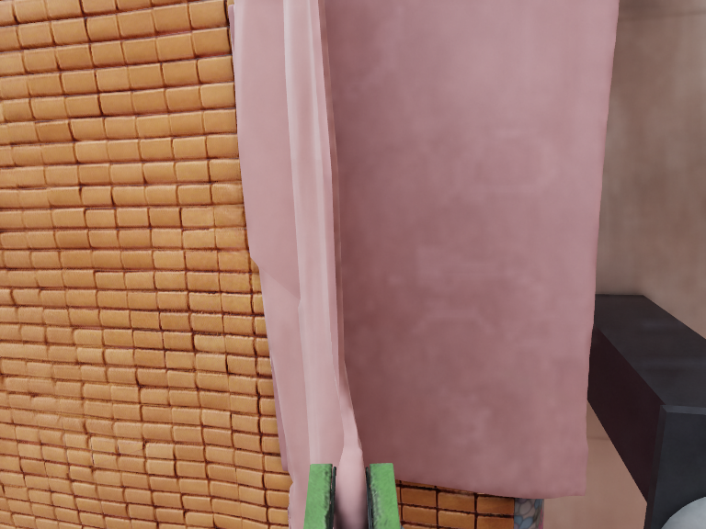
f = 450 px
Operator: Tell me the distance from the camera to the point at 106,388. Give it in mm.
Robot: 505 mm.
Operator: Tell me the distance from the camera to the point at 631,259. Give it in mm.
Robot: 850 mm.
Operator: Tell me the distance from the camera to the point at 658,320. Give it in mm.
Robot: 728 mm.
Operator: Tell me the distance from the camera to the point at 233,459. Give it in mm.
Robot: 488 mm.
